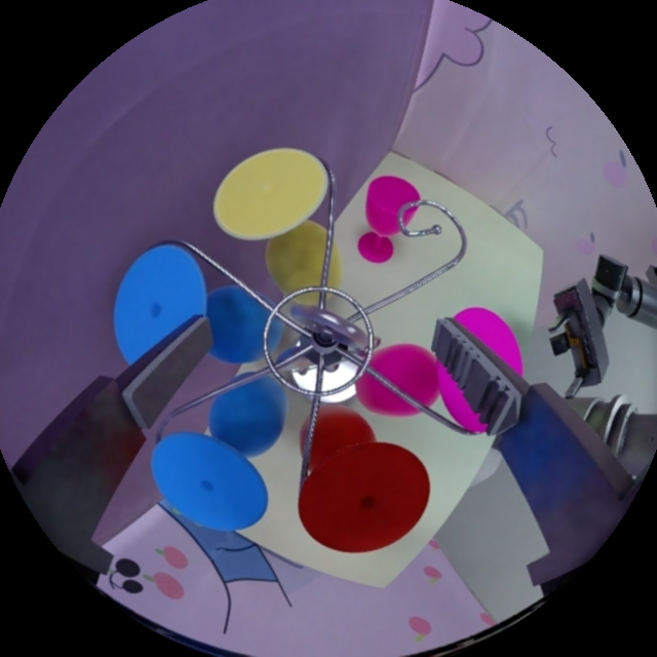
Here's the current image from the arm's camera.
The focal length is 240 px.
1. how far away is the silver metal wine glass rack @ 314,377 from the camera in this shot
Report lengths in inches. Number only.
16.0
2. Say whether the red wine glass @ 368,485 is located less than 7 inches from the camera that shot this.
yep
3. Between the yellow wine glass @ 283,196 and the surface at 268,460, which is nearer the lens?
yellow wine glass @ 283,196
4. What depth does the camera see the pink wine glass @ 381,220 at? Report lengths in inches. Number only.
12.9
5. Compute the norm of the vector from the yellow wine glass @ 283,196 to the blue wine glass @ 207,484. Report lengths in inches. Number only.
7.0
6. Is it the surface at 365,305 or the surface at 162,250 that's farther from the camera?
surface at 365,305
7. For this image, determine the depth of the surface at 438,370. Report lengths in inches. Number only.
4.5
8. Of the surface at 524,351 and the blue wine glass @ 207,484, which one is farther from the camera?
surface at 524,351
